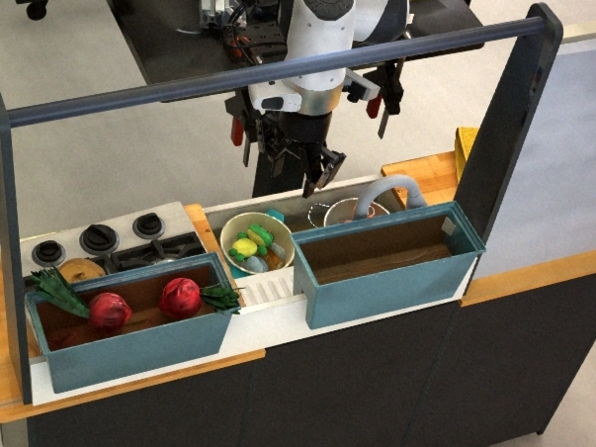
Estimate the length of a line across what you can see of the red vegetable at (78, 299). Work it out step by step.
Actual size ≈ 13.7 cm
Edges: (30, 275), (126, 323)
Size in the image = √((126 - 30)² + (323 - 275)²) = 107 px
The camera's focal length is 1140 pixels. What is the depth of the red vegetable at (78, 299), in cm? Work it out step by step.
Distance = focal length · actual size / size in the image = 1140 · 13.7 / 107 = 146.0 cm
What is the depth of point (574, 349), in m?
2.056
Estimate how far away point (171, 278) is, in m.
1.533
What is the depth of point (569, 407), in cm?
235.0
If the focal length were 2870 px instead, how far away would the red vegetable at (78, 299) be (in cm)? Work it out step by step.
Distance = focal length · actual size / size in the image = 2870 · 13.7 / 107 = 367.5 cm
